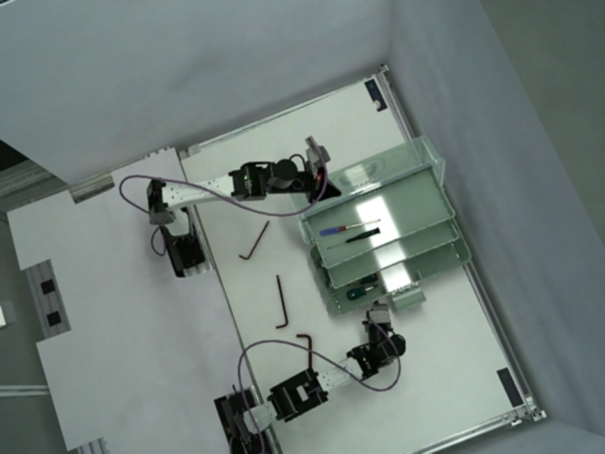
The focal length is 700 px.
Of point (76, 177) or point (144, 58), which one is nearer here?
point (144, 58)

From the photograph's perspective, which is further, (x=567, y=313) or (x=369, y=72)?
(x=369, y=72)

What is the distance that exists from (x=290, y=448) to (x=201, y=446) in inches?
10.40

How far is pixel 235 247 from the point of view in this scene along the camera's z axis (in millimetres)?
2193

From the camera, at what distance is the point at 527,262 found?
5.372 feet

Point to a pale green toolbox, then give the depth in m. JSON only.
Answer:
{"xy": [384, 180], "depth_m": 1.850}

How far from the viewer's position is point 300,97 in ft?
7.558

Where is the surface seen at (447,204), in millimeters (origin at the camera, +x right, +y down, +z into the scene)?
(396, -61, 1903)

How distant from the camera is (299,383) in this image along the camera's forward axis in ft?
5.573

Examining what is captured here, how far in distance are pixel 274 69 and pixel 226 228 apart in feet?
1.701

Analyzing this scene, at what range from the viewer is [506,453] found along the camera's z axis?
1.802 metres

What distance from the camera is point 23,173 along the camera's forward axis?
7.300 ft

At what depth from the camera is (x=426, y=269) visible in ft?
6.930

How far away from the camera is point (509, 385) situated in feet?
6.628

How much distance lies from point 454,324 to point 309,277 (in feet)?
1.491

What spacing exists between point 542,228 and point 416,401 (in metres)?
0.799

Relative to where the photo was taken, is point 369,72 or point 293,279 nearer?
point 293,279

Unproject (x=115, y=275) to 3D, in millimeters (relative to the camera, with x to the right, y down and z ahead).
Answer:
(-589, 153, 2200)
